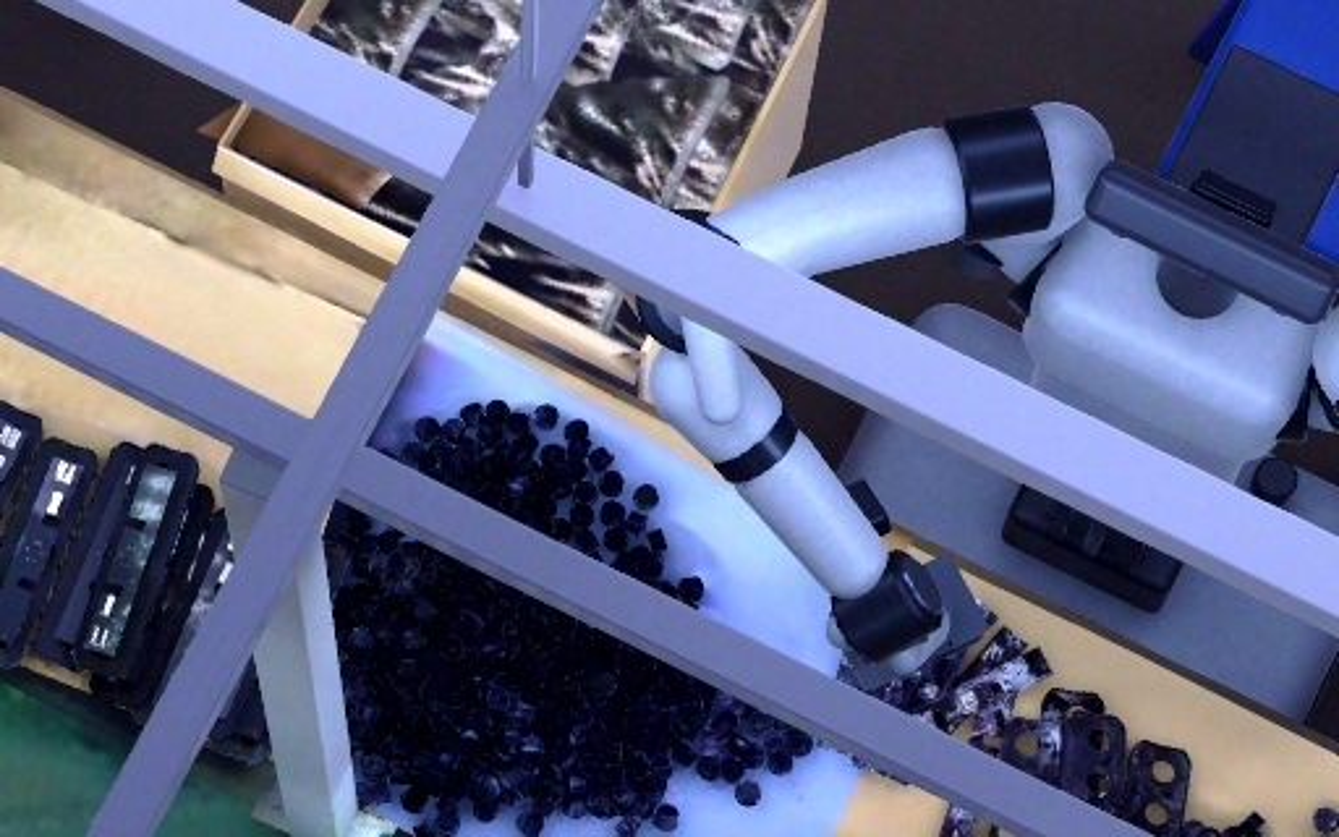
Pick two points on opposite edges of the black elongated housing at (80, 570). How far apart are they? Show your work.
True size ≈ 17.8 cm
Edges: (55, 664), (114, 447)
Size in the image = sqrt((114 - 55)^2 + (664 - 447)^2) = 225 px
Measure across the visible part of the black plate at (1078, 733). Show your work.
True size ≈ 5.1 cm
Edges: (1061, 761), (1124, 765)
Size in the image = sqrt((1124 - 1061)^2 + (765 - 761)^2) = 63 px
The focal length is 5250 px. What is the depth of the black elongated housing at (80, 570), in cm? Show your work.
Distance from the camera = focal length * true size / size in the image = 5250 * 17.8 / 225 = 415.3 cm
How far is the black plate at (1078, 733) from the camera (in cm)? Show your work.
Distance from the camera = focal length * true size / size in the image = 5250 * 5.1 / 63 = 425.0 cm
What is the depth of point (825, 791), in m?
4.087
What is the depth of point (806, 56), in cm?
428.5
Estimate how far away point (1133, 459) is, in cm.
321.6
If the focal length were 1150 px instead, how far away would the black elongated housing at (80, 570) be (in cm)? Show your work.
Distance from the camera = focal length * true size / size in the image = 1150 * 17.8 / 225 = 91.0 cm
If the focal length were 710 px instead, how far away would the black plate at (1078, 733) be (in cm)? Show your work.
Distance from the camera = focal length * true size / size in the image = 710 * 5.1 / 63 = 57.5 cm
